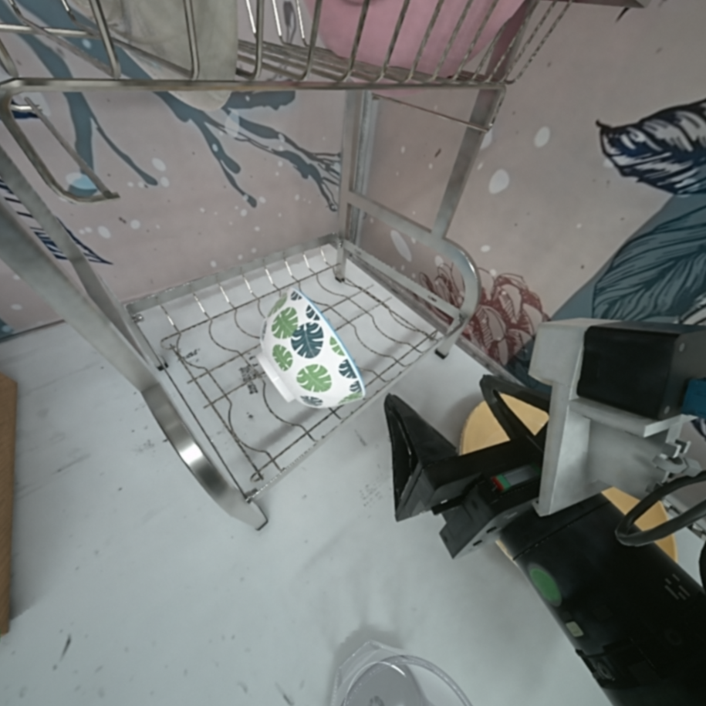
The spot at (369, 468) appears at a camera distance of 282 mm.
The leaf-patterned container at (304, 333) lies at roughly 188 mm from the camera.
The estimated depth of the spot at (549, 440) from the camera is 121 mm.
